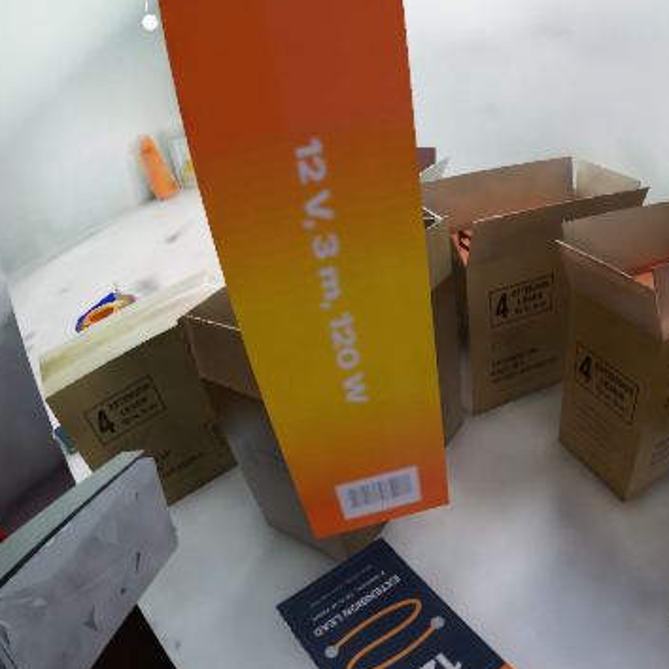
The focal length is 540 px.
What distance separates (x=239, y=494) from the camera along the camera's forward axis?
0.584 meters

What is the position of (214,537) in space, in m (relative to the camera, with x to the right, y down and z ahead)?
(-0.135, 0.210, 0.536)

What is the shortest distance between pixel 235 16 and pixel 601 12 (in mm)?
859

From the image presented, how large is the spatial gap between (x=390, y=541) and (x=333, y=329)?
1.305ft

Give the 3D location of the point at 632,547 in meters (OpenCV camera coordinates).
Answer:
(0.274, 0.193, 0.411)

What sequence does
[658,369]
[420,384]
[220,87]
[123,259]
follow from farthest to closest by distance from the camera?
[123,259], [658,369], [420,384], [220,87]

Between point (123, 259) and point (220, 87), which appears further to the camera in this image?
point (123, 259)

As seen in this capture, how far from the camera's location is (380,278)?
140 mm

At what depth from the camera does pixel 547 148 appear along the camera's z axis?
0.901 metres

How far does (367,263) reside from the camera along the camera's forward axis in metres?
0.137

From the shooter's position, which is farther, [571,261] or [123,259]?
[123,259]

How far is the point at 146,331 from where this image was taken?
0.529 metres

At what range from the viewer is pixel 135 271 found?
1.305m

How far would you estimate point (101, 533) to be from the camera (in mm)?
59

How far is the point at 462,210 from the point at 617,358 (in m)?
0.270

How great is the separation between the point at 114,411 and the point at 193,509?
15.0 centimetres

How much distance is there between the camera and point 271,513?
1.666 feet
